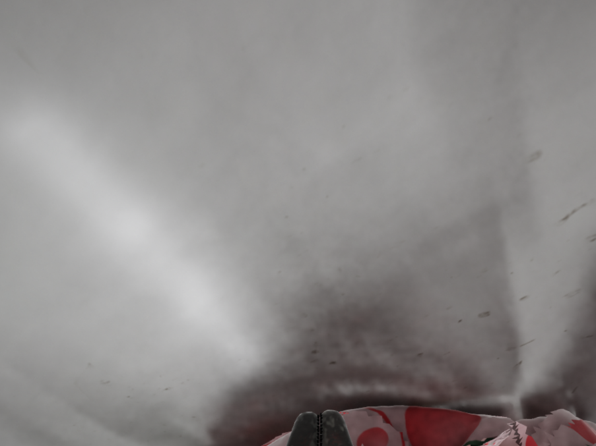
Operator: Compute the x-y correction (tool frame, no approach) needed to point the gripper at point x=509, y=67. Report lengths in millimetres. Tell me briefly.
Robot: Slide 70 millimetres right and 79 millimetres up.
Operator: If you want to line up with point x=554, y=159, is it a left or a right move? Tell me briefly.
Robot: Looks like right.
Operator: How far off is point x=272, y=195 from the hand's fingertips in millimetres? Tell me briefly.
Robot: 93 millimetres in a straight line.
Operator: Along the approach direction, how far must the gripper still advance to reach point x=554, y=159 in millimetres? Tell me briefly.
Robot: That'd be 95 millimetres.
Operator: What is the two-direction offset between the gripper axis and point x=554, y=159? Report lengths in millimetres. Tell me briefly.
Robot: You'd move 100 millimetres right and 43 millimetres up.
